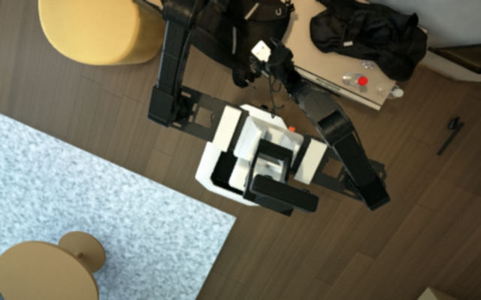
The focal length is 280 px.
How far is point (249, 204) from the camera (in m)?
1.89
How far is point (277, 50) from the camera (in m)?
0.78
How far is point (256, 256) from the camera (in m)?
2.31
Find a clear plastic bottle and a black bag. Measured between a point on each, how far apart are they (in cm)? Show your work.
Clear plastic bottle: pixel (351, 82), depth ≈ 108.2 cm
Black bag: pixel (409, 43), depth ≈ 105.1 cm
Difference across the image ≈ 25.1 cm
Depth difference = 108.2 - 105.1 = 3.1 cm
Straight-line distance = √(difference across the image² + depth difference²) = √(25.1² + 3.1²) = 25.3 cm
